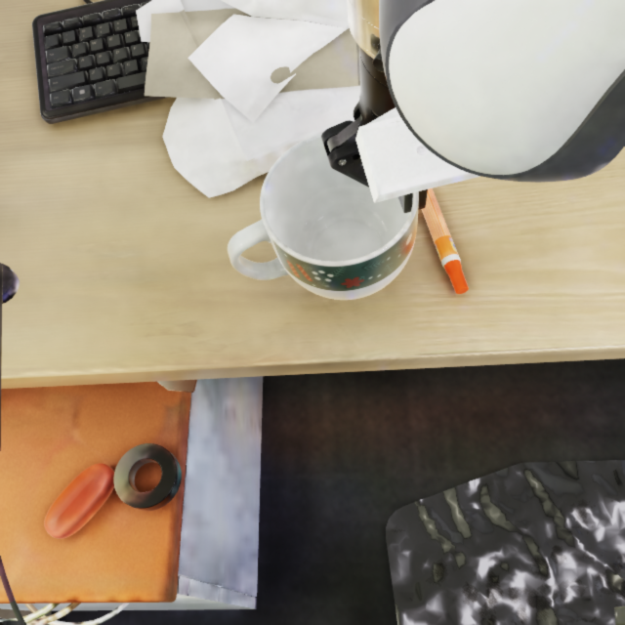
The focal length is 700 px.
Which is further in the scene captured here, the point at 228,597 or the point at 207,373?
the point at 228,597

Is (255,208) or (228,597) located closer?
(255,208)

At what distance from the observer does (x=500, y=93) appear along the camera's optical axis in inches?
8.36

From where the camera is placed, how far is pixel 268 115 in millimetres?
663

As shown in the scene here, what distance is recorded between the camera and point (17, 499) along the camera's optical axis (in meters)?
0.728

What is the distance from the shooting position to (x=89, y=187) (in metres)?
0.696

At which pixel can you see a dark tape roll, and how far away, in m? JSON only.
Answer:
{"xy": [174, 475], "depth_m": 0.704}

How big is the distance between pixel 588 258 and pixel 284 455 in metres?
0.798

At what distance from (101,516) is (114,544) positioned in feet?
0.109

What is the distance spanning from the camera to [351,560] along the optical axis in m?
1.198

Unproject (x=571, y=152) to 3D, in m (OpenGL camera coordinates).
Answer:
(0.084, 0.051, -0.224)

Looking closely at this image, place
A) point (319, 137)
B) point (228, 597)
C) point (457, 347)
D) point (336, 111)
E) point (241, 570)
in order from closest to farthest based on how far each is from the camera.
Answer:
1. point (319, 137)
2. point (457, 347)
3. point (336, 111)
4. point (228, 597)
5. point (241, 570)

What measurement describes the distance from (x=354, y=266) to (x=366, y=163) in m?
0.152

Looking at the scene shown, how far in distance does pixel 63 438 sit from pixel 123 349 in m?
0.197

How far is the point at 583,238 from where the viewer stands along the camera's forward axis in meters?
0.621

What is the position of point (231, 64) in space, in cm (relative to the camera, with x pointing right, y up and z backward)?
(-7.7, 23.8, -66.9)

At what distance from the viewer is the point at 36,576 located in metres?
0.694

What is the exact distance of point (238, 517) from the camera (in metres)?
1.036

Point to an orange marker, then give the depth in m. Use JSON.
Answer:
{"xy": [434, 219], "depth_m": 0.625}
